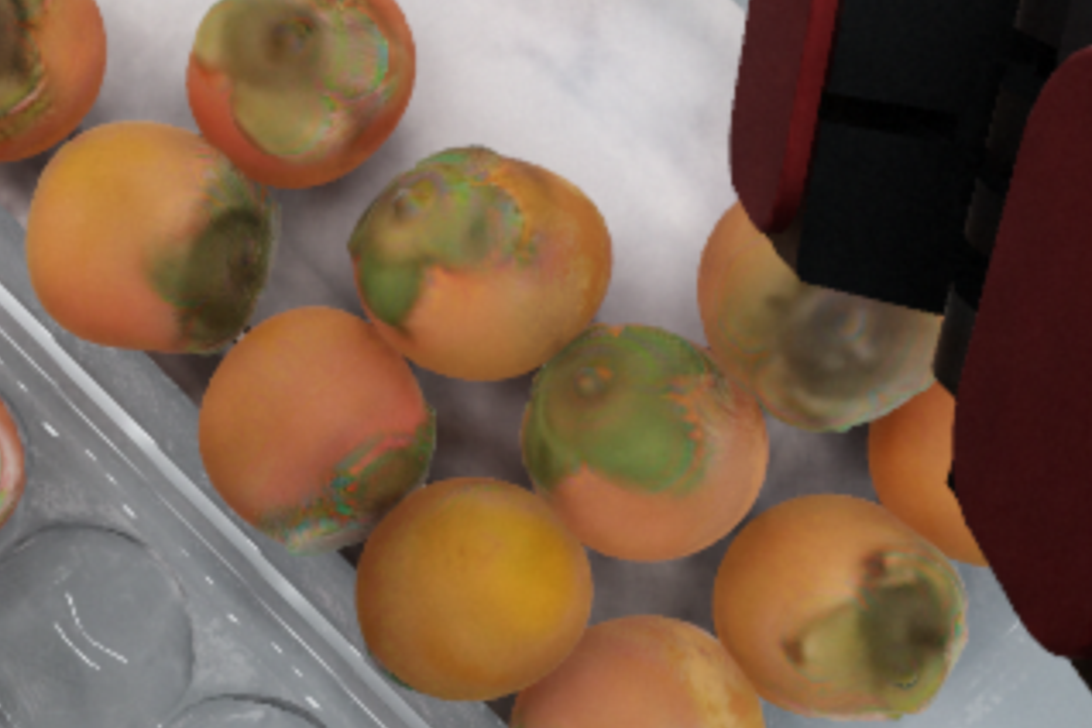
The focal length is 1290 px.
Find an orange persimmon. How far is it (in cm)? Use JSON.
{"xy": [654, 451], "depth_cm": 20.5}
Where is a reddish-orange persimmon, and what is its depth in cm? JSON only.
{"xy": [286, 97], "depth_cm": 21.2}
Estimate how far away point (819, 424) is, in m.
0.211
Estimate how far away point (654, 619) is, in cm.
23.2
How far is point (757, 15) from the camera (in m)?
0.151
